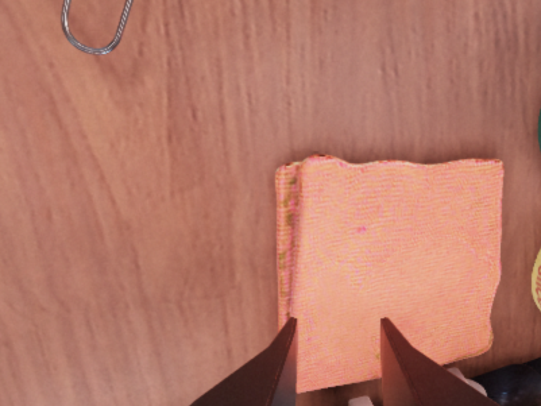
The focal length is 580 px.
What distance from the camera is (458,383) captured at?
0.468 feet

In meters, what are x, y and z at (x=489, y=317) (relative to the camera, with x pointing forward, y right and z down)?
(0.268, 0.106, 0.055)

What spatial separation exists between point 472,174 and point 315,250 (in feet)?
0.250

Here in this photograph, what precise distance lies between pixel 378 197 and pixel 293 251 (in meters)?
0.041

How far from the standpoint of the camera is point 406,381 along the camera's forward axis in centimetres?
14.7

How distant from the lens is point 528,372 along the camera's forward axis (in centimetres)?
27.8

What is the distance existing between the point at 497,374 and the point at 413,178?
123 mm

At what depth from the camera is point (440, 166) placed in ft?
0.775

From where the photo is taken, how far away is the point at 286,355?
0.167 m

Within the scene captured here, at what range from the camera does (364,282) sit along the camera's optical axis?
24.3 cm

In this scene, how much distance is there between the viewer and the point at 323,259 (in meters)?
0.234

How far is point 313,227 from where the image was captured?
0.748 feet

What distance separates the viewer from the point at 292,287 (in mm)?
241

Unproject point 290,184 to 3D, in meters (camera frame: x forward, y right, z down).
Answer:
(0.227, 0.008, -0.007)

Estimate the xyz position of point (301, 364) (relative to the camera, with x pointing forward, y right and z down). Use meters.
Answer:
(0.248, 0.014, 0.071)
